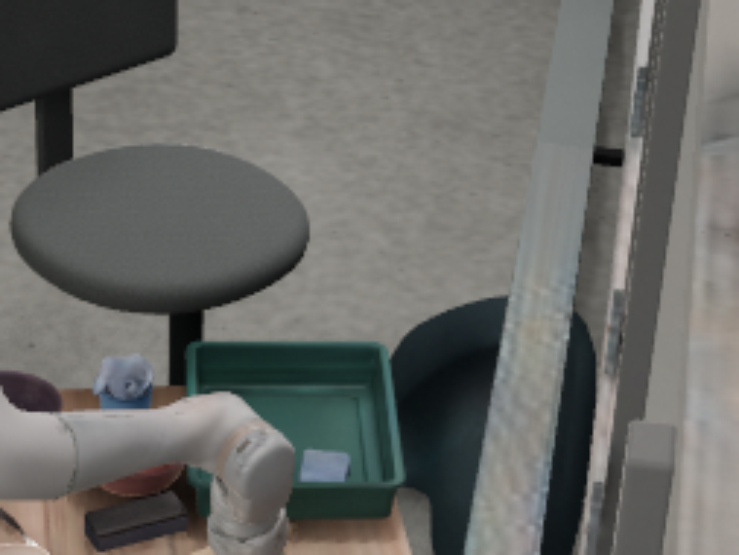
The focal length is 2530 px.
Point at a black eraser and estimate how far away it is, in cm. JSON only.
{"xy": [141, 515], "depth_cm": 317.0}
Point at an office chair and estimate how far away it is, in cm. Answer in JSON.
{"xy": [129, 220], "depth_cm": 369.9}
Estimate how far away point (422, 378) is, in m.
3.969
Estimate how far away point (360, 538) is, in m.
3.202
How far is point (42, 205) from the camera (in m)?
3.720
